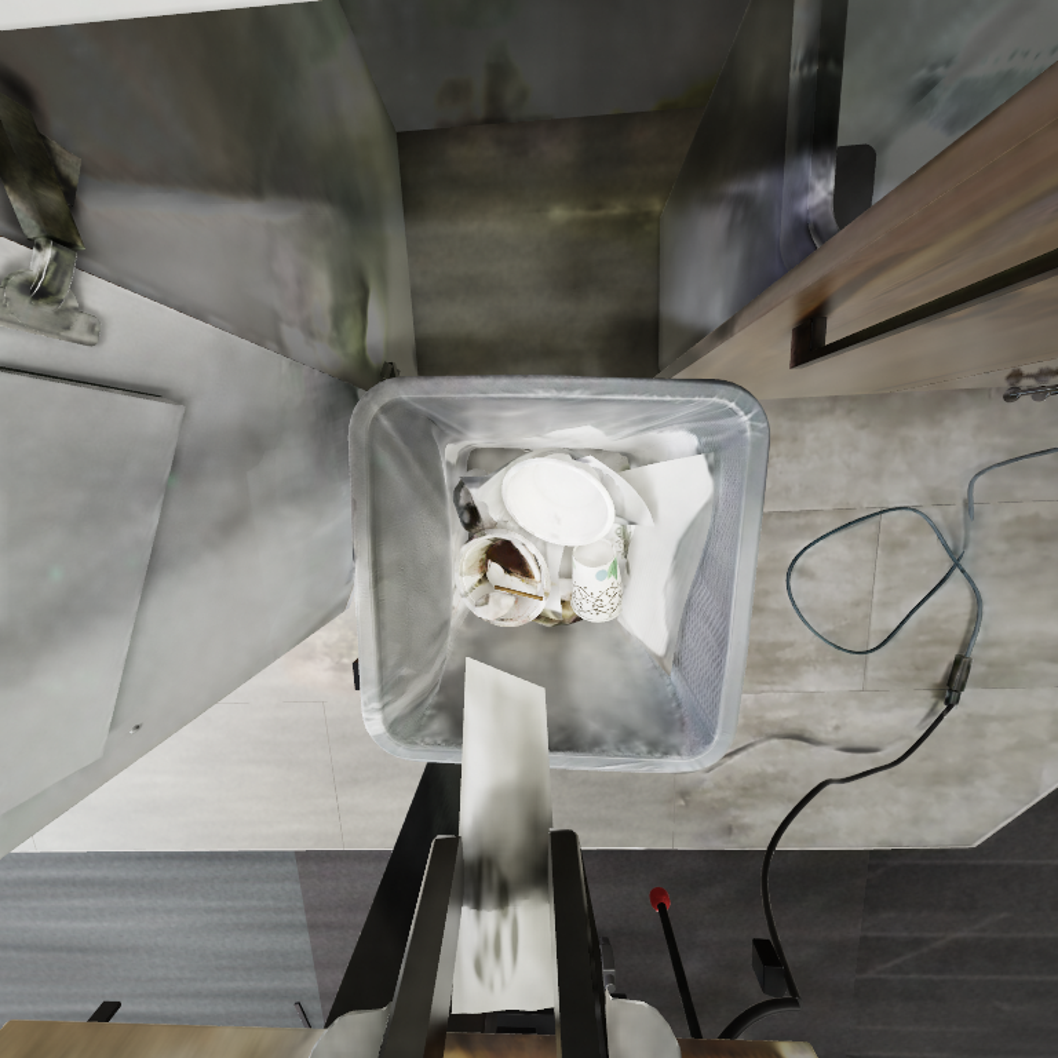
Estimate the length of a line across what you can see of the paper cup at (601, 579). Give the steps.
Real size ≈ 7.0 cm
Opposite edges: (573, 579), (621, 579)
Size in the image = 621 - 573 = 48 px
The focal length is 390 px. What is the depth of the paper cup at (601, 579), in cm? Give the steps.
Distance from the camera = focal length * real size / size in the image = 390 * 7.0 / 48 = 56.9 cm
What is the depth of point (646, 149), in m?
0.795
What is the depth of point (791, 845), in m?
1.056
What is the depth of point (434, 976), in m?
0.069
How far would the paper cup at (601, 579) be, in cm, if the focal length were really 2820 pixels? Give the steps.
Distance from the camera = focal length * real size / size in the image = 2820 * 7.0 / 48 = 411.2 cm
